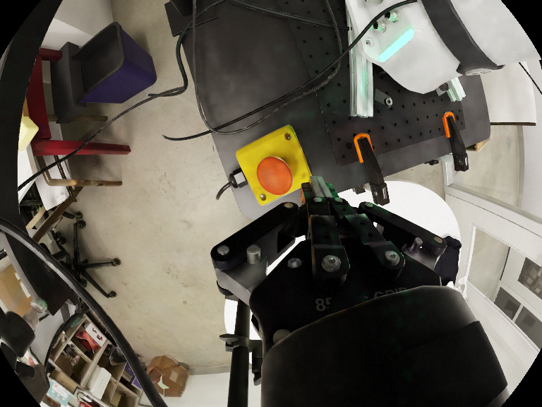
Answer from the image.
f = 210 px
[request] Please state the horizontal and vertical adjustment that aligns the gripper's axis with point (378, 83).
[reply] Roughly 0.128 metres right and 0.100 metres up.
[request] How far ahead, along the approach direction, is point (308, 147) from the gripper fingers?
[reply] 0.139 metres or so.
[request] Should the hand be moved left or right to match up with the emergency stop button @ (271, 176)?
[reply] The answer is left.
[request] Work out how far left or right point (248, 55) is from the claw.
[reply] 0.065 metres left to line up with point (248, 55).
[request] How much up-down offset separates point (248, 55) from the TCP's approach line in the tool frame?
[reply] Nudge it 0.129 metres up.
